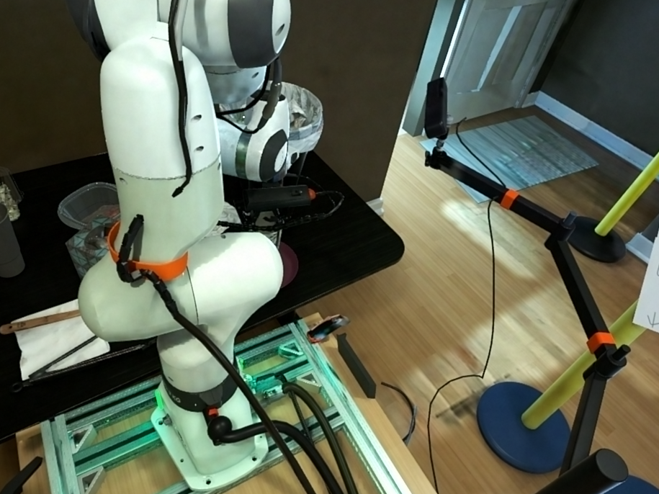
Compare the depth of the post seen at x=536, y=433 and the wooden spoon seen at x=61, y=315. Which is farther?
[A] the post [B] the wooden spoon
A
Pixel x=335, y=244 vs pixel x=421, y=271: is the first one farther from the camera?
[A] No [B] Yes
A
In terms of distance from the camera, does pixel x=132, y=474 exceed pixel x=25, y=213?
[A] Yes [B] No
B
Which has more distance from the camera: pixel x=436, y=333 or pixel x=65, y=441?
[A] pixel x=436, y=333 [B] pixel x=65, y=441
A
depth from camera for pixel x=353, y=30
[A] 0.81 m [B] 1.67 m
B
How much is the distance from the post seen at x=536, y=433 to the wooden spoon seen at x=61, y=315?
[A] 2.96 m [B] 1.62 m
B
